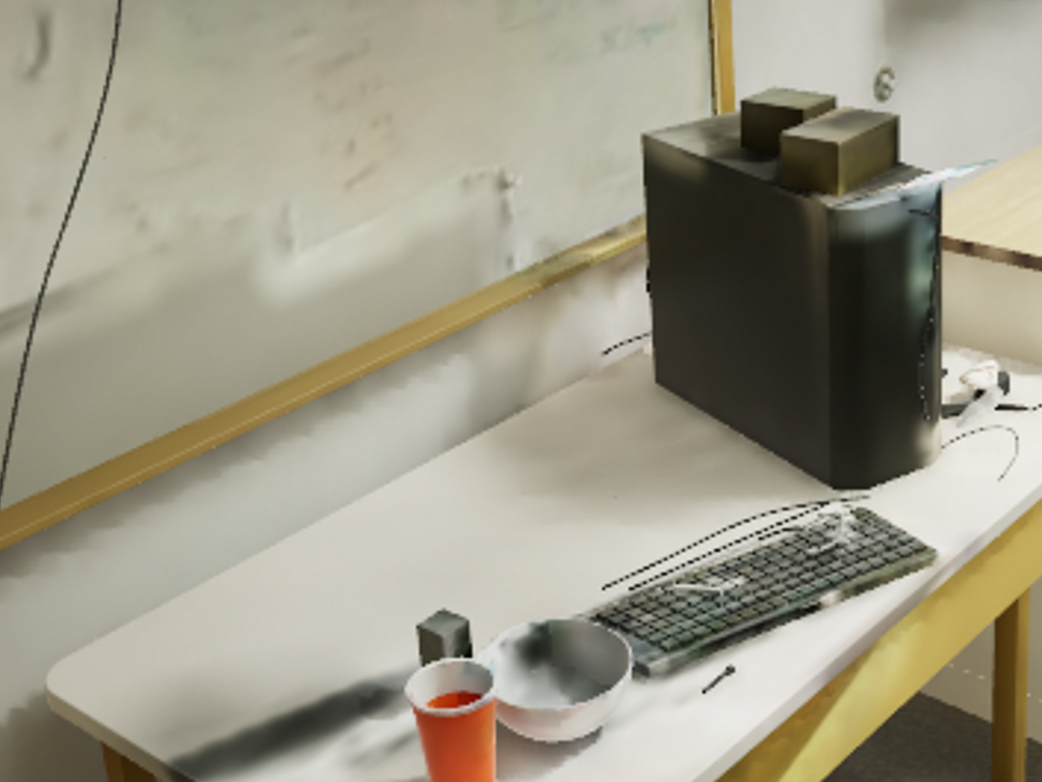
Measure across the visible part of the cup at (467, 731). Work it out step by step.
True size ~ 7.8 cm
Edge pixels: (419, 731), (495, 731)
Size in the image = 495 - 419 = 76 px
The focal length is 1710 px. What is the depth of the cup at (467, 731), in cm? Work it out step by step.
Depth = focal length * true size / size in the image = 1710 * 7.8 / 76 = 175.5 cm
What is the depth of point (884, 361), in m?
2.299
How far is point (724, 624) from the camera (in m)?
2.017
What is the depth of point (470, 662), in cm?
179.6
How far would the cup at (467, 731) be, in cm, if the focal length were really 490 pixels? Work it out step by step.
Depth = focal length * true size / size in the image = 490 * 7.8 / 76 = 50.3 cm
